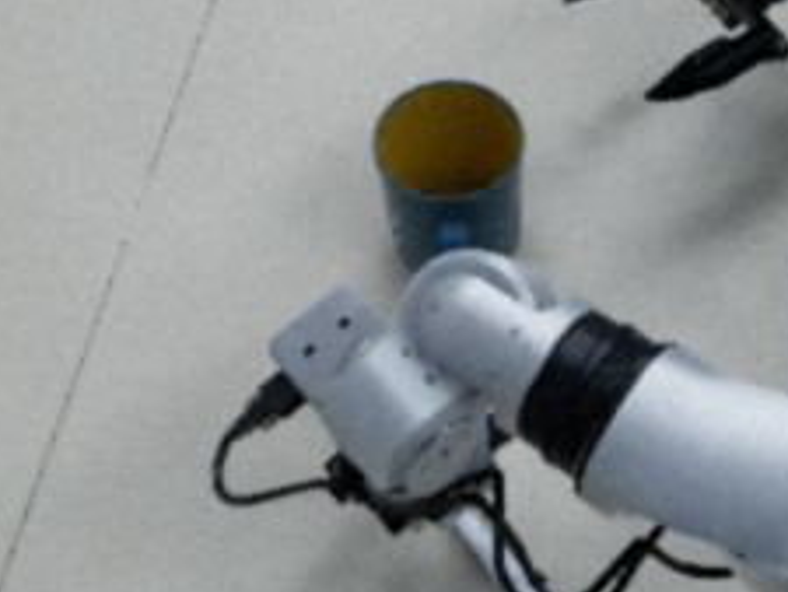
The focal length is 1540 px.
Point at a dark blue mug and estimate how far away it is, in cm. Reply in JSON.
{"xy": [439, 183], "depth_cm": 91.4}
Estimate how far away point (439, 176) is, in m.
0.91
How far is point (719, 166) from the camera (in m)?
0.93
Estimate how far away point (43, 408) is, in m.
0.83
